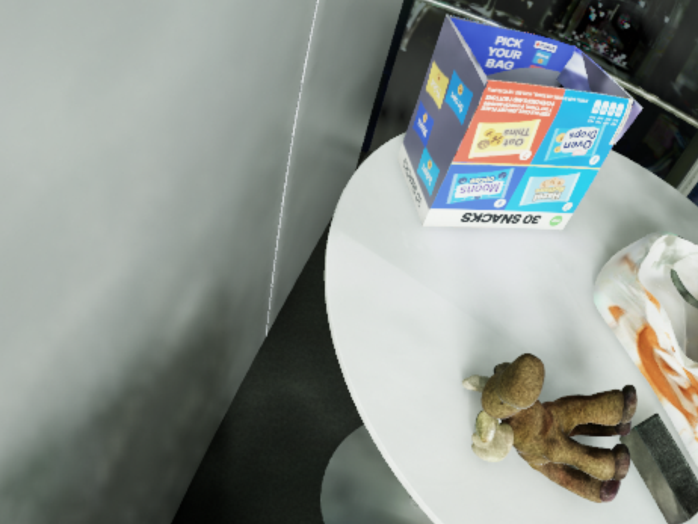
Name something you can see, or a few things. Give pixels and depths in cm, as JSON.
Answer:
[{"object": "brown moose toy", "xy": [547, 437], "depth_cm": 40.1}, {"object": "black duster", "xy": [648, 443], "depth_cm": 44.3}]

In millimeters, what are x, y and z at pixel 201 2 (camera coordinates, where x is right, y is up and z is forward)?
(-176, 303, 516)

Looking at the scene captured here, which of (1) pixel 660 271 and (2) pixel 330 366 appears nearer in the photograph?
(1) pixel 660 271

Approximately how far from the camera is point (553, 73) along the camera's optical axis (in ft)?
2.225

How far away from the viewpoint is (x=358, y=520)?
1347 millimetres

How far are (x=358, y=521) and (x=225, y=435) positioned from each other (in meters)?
0.483

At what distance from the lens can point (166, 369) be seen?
2.862 feet

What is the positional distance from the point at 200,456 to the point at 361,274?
1.059 meters

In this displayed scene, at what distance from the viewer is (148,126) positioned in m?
0.531

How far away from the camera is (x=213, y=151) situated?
73.9 centimetres

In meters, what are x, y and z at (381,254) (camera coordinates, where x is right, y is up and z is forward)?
(0.039, 0.009, 0.597)

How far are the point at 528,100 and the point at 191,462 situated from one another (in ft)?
4.040

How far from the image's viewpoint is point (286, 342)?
1735 millimetres

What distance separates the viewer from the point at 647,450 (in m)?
0.438

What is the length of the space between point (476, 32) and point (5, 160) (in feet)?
1.837

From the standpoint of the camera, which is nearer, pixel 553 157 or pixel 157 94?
pixel 157 94

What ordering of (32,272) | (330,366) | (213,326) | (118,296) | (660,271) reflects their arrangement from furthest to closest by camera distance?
(330,366) > (213,326) > (660,271) > (118,296) > (32,272)

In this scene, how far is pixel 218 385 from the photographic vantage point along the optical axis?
1297 millimetres
